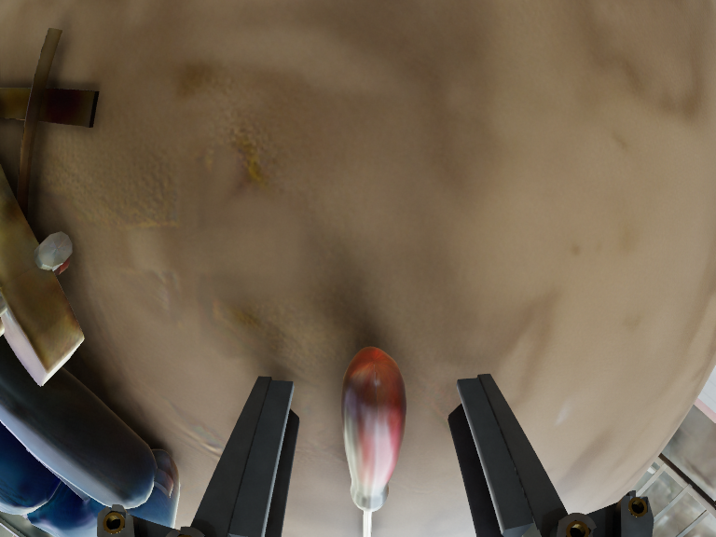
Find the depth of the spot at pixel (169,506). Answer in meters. Close to 0.110m.
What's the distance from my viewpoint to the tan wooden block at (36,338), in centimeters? Somewhere near 6.5cm.
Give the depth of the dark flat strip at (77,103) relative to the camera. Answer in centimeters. Estimated at 7.0cm.
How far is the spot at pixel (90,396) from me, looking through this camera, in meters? The camera is 0.102m from the spot at pixel (90,396).
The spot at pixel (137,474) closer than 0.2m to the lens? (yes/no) Yes.
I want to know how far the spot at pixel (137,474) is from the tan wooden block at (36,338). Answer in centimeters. Roughly 7.1cm in a straight line.
